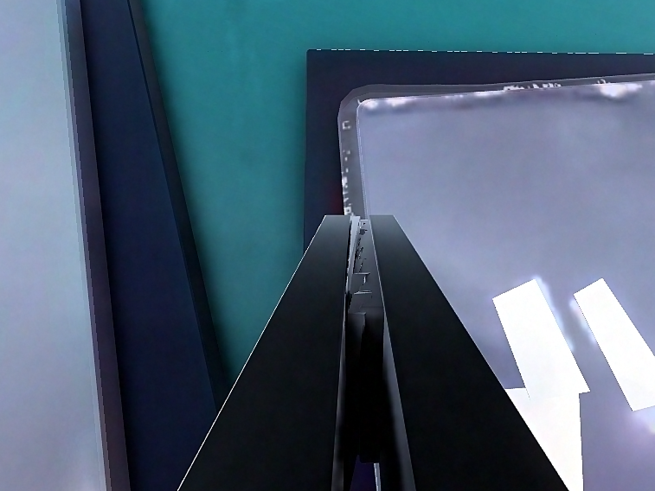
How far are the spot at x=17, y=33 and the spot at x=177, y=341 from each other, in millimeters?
178 millimeters
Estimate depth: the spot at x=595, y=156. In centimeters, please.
13 centimeters
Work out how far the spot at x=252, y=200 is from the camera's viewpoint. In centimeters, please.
18 centimeters
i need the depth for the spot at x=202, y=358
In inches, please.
6 inches
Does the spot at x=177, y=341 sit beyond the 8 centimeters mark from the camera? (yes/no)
Yes
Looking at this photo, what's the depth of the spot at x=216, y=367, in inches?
6 inches
